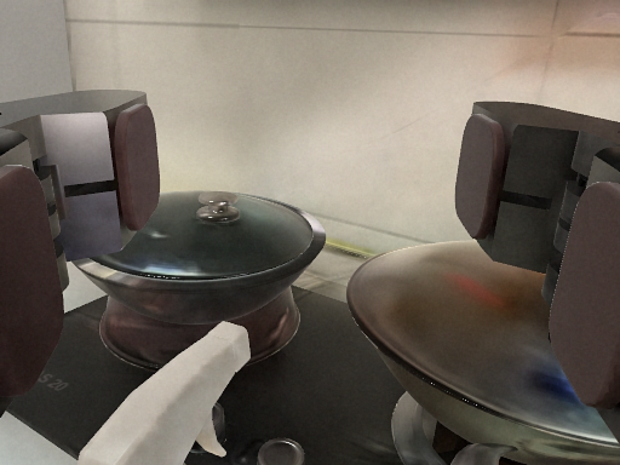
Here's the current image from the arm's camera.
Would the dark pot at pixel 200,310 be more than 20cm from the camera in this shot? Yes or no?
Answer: yes
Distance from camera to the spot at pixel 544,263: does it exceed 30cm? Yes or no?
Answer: no
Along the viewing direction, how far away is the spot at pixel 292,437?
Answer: about 47.5cm
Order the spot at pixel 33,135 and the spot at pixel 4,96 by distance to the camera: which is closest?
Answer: the spot at pixel 33,135
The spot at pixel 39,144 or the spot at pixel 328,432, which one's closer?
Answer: the spot at pixel 39,144
